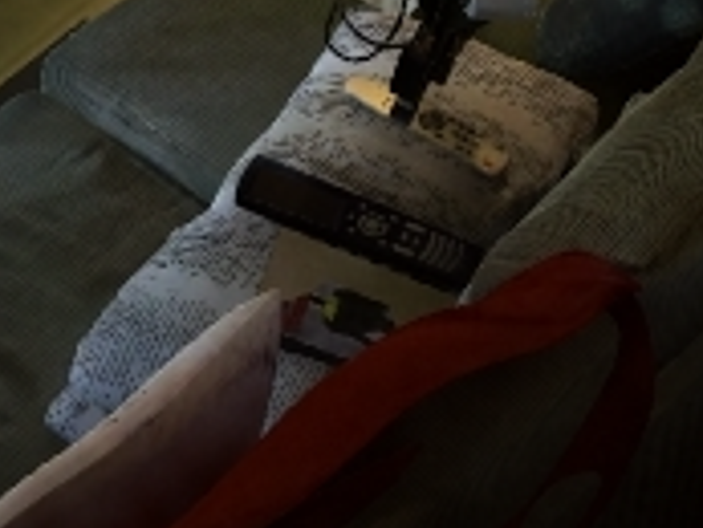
From the lens, the red blanket at (278, 521) is about 3.47m away.
The depth of the spot at (526, 513) is 3.71m.
The spot at (103, 335) lies at roughly 4.07m from the camera.
The red blanket at (278, 521) and the spot at (282, 209) sit about 0.70m from each other.
From where the picture was taken, the spot at (509, 209) is about 4.22m away.
